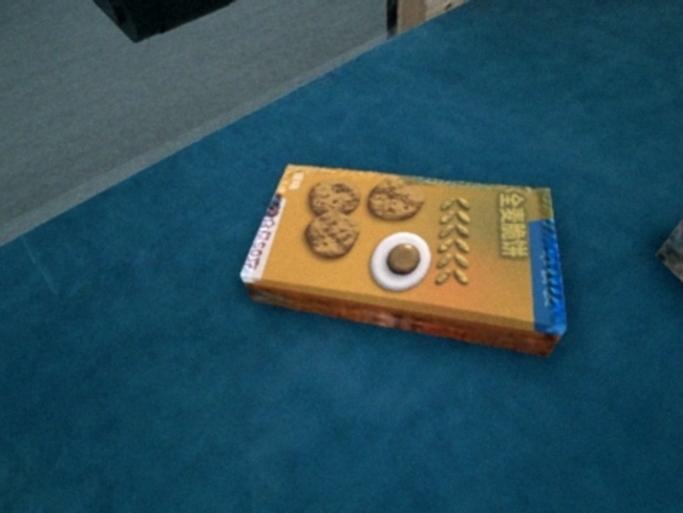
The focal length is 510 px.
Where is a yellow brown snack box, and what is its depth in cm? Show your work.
Position in the image: (367, 232)
Edges: (263, 219), (562, 275)
Apparent size = sqrt((562 - 263)^2 + (275 - 219)^2) = 304 px
Physical size: about 14.9 cm
Distance from the camera = focal length * physical size / apparent size = 510 * 14.9 / 304 = 25.0 cm
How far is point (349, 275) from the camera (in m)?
0.242
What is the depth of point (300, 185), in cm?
28.6
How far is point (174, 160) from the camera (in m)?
0.345
